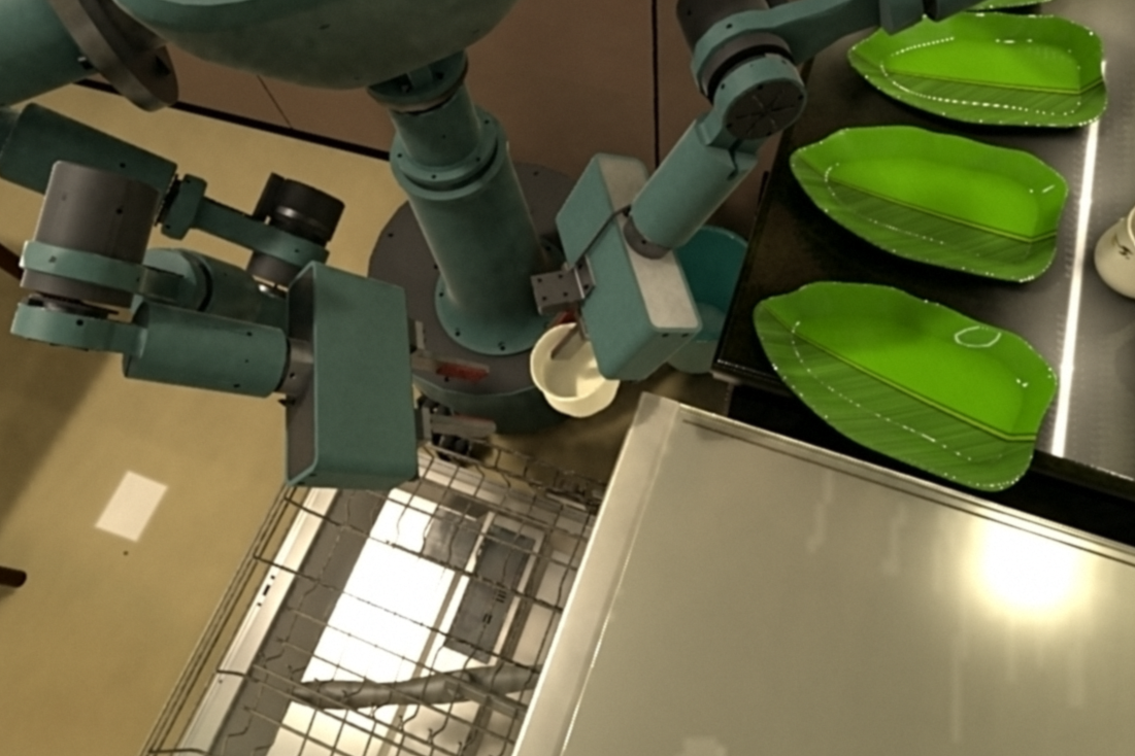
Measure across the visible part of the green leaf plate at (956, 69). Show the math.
Physical span ≈ 24.1 cm
Edges: (849, 63), (1101, 72)
Span in pixels = √((1101 − 849)² + (72 − 63)²) = 252 px
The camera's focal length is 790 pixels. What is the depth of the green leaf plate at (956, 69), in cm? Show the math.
Distance = focal length × physical span ÷ span in pixels = 790 × 24.1 ÷ 252 = 75.6 cm
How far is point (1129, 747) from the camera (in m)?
0.560
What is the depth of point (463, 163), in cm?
101.4
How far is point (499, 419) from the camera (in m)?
1.449
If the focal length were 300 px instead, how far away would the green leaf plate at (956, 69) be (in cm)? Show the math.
Distance = focal length × physical span ÷ span in pixels = 300 × 24.1 ÷ 252 = 28.7 cm
